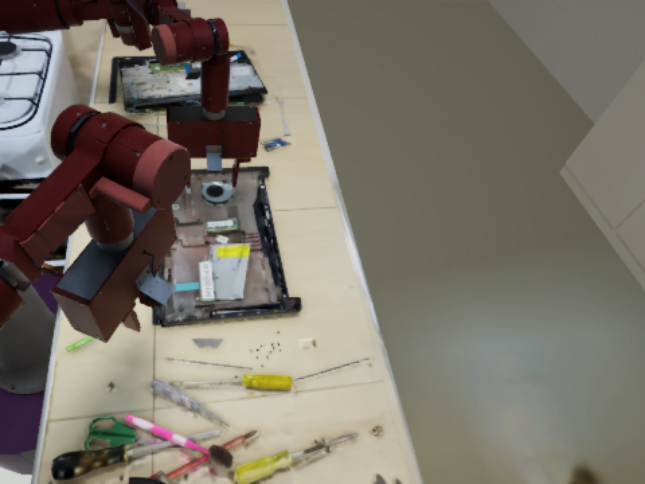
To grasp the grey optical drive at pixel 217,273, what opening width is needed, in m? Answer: 0.087 metres
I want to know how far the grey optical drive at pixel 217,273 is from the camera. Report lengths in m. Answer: 0.877 metres
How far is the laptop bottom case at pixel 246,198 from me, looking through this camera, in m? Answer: 1.013 metres
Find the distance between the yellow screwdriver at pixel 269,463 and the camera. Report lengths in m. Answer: 0.677 metres
